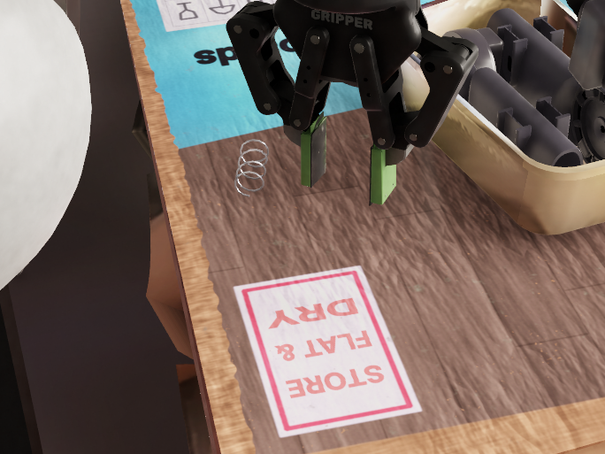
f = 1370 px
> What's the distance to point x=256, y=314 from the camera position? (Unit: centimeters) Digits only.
83
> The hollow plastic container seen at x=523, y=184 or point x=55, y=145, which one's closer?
point x=55, y=145
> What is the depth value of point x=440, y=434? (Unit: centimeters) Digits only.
75
